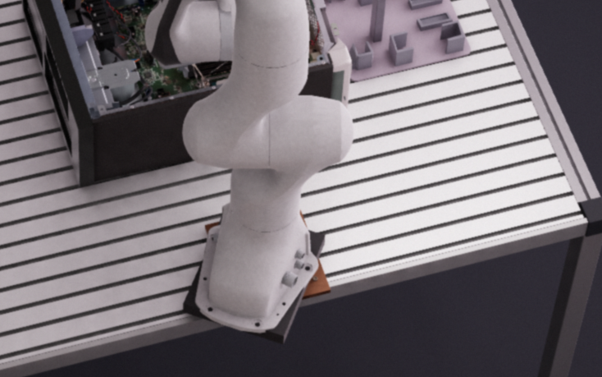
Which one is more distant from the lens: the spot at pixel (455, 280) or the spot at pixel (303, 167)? The spot at pixel (455, 280)
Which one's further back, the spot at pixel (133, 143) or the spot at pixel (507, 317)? The spot at pixel (507, 317)
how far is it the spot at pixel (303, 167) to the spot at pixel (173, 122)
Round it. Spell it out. Thirty-nine centimetres
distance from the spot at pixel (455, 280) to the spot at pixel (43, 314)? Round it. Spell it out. One hundred twenty-three centimetres
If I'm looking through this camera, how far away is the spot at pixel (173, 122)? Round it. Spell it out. Four hundred three centimetres
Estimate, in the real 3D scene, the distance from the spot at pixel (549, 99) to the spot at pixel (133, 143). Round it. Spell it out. Seventy-three centimetres
